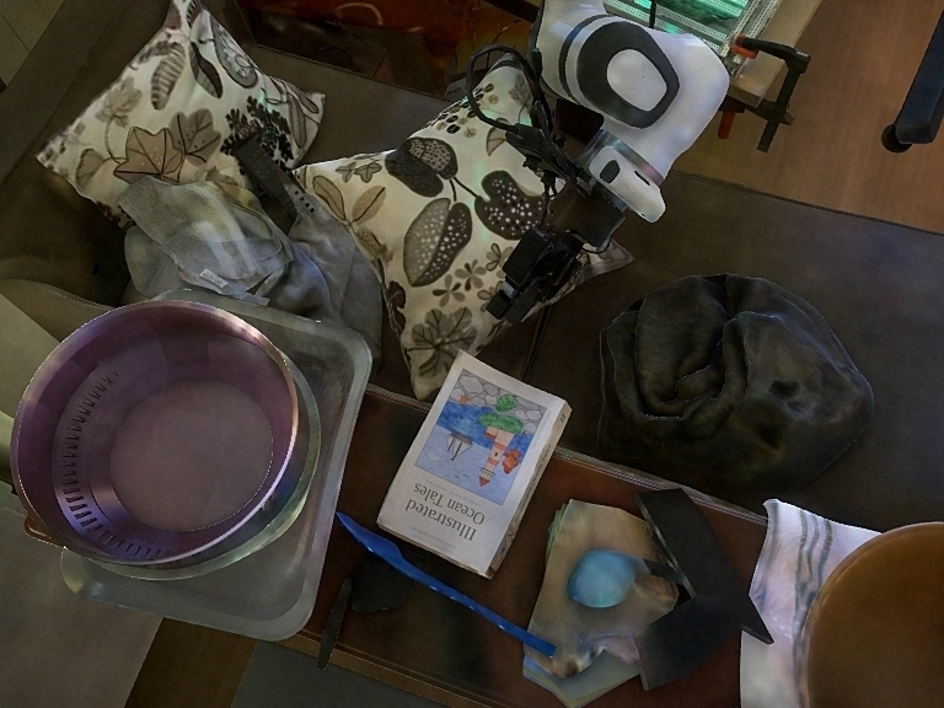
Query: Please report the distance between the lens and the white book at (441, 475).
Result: Looks like 1.03 m.
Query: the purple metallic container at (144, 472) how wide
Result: That'd be about 0.25 m.
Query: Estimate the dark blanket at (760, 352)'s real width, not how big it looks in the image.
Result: Roughly 0.44 m.
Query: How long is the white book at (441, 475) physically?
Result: Looks like 0.20 m.
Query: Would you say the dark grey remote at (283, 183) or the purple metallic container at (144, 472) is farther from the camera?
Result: The dark grey remote sits farther back.
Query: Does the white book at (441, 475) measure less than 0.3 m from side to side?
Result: Yes
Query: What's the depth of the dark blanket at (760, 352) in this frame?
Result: It's about 1.53 m away.
